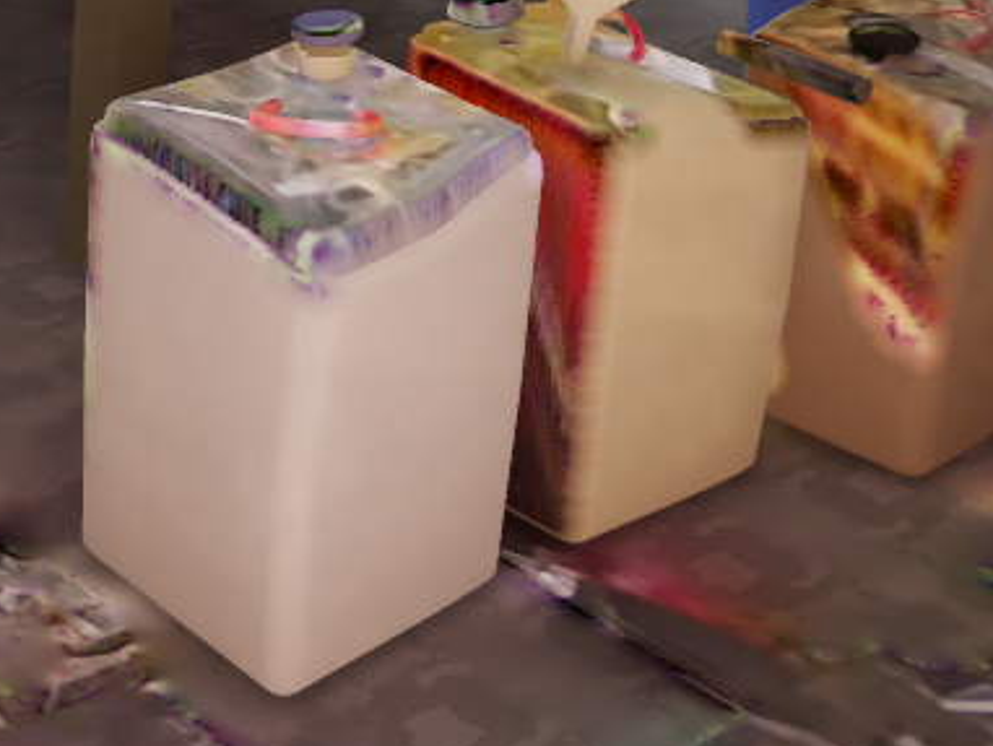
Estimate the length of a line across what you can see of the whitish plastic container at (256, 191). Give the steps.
Actual size ≈ 31.3 cm
Edges: (85, 353), (519, 384)
Size in the image = √((519 - 85)² + (384 - 353)²) = 435 px
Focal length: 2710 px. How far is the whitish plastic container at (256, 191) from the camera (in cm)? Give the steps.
Distance from the camera = focal length · actual size / size in the image = 2710 · 31.3 / 435 = 195.0 cm
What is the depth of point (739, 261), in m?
2.116
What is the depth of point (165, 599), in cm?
194.9
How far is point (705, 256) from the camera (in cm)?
208.7
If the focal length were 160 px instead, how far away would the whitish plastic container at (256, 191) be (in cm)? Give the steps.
Distance from the camera = focal length · actual size / size in the image = 160 · 31.3 / 435 = 11.5 cm
